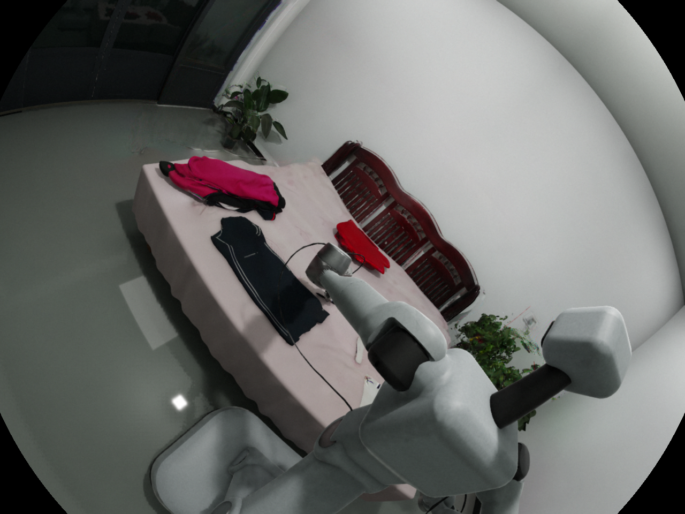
Euclidean the leafy plant at (478, 333)–the folded red cloth at (374, 258) - 91 cm
point (122, 402) z-depth - 72 cm
straight-line distance point (506, 376) to the potted plant at (234, 136) - 287 cm
camera-to-folded red cloth at (374, 258) distance - 174 cm
the potted plant at (234, 136) distance from lens - 214 cm
the leafy plant at (478, 333) distance to camera - 158 cm
proximity winner point (414, 132) vs point (313, 291) - point (313, 291)
